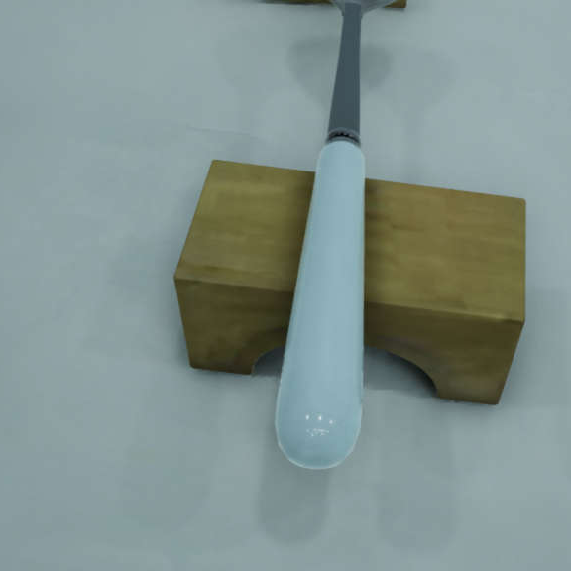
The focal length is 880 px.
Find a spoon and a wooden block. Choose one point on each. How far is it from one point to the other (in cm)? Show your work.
Spoon: at (337, 285), depth ≈ 13.4 cm
Wooden block: at (471, 310), depth ≈ 14.7 cm
Difference across the image ≈ 2.2 cm
Depth difference = 14.7 - 13.4 = 1.3 cm
Total distance = √(difference across the image² + depth difference²) = √(2.2² + 1.3²) = 2.6 cm
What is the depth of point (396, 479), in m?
0.158
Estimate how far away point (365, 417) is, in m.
0.166
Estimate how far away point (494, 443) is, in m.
0.165
